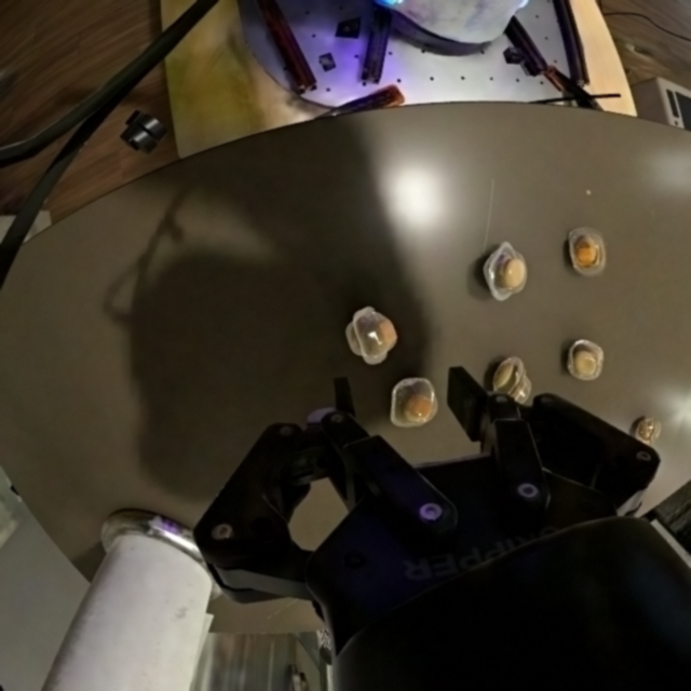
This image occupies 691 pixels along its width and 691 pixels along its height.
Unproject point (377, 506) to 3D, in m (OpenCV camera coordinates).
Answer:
(0.008, 0.041, 0.080)

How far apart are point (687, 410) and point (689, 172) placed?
0.362m

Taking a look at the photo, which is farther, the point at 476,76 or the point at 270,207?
the point at 476,76

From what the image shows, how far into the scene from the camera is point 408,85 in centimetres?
29.8

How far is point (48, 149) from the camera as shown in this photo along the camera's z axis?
2.901ft

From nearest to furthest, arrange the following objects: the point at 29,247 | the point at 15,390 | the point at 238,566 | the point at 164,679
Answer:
1. the point at 238,566
2. the point at 164,679
3. the point at 29,247
4. the point at 15,390

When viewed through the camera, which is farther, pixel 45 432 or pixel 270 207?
pixel 45 432

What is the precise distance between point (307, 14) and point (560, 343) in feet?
1.504

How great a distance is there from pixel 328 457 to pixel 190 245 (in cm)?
20.6

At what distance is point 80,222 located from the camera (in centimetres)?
22.3

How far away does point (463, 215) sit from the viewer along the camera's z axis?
0.247 m

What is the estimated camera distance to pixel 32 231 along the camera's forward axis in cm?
87.9

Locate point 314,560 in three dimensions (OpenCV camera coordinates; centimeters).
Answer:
(-0.7, 4.7, 6.5)

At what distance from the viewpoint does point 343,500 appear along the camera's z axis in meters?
0.111

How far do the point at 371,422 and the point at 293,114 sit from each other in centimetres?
33.2

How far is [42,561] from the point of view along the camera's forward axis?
48.4 centimetres

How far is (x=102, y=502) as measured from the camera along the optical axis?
0.315 metres
